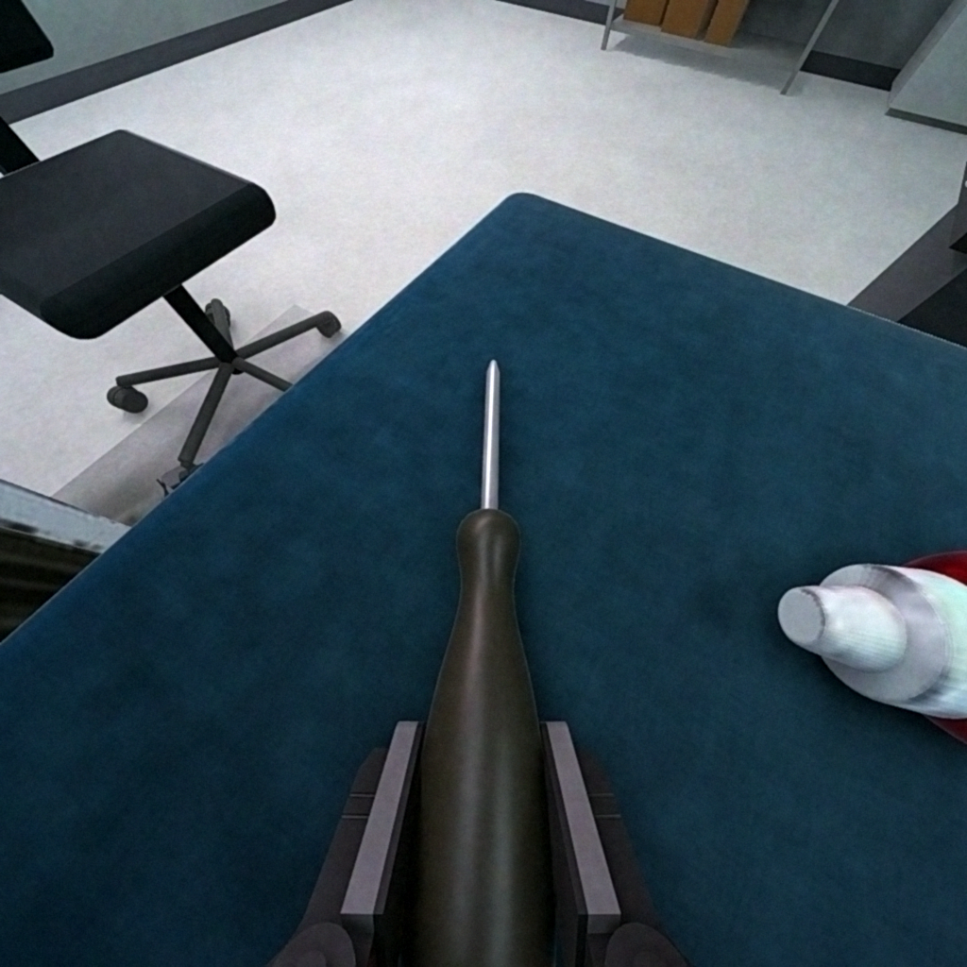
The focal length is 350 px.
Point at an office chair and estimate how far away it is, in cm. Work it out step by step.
Pixel: (76, 237)
Edges: (55, 330), (236, 174)
Span in the image = sqrt((236 - 55)^2 + (330 - 174)^2) = 239 px
Real span ≈ 42.3 cm
Distance = focal length * real span / span in the image = 350 * 42.3 / 239 = 61.9 cm
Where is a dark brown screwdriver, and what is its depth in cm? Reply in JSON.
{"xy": [464, 867], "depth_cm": 6.4}
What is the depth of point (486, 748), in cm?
7.4
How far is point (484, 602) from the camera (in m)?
0.095
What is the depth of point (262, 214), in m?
0.674
